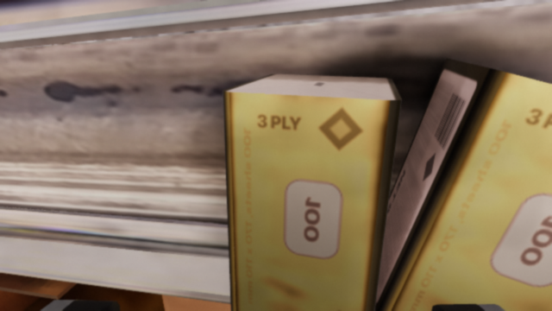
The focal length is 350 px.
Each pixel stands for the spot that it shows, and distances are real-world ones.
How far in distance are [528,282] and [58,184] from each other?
0.32 metres

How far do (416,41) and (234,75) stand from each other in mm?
108

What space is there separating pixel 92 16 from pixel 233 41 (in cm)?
7.8

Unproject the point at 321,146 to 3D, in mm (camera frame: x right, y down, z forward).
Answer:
(18, -4, 135)

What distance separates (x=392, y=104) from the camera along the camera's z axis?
0.12m

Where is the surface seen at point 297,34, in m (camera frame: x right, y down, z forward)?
(0.012, -0.071, 0.202)

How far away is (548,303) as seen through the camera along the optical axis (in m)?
0.13

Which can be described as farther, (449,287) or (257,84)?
(257,84)

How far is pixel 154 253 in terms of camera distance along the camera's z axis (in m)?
0.26

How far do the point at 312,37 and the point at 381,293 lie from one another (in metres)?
0.14

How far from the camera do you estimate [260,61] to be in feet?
0.70

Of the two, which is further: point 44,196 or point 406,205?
point 44,196

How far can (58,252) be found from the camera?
27.3cm

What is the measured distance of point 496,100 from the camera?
0.375ft

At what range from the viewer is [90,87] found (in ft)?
0.82

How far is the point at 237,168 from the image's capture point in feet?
0.48

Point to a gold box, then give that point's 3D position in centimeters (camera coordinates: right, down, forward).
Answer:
[337, 154], at (2.4, -0.1, 13.4)

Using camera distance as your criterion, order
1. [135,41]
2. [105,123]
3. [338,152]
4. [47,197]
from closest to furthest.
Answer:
[338,152], [135,41], [105,123], [47,197]
